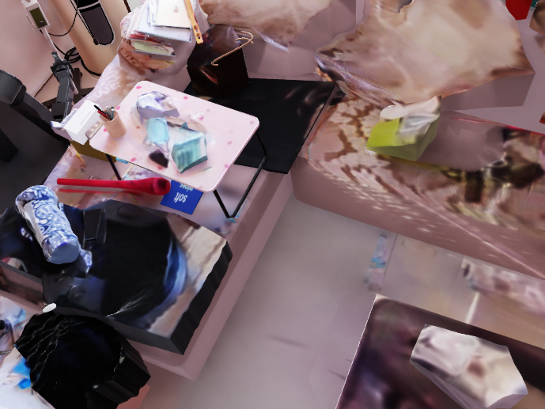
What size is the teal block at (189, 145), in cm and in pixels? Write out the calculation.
Actual size: about 15.1 cm
Edge pixels: (170, 155), (205, 137)
Apparent size = sqrt((205 - 170)^2 + (155 - 137)^2) = 39 px
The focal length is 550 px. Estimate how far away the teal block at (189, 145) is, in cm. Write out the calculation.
Depth = focal length * actual size / apparent size = 550 * 15.1 / 39 = 212.9 cm
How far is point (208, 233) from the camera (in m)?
2.114
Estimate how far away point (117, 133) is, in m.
2.182
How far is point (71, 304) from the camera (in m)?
1.971
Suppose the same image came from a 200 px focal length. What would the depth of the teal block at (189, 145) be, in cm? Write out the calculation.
Depth = focal length * actual size / apparent size = 200 * 15.1 / 39 = 77.4 cm
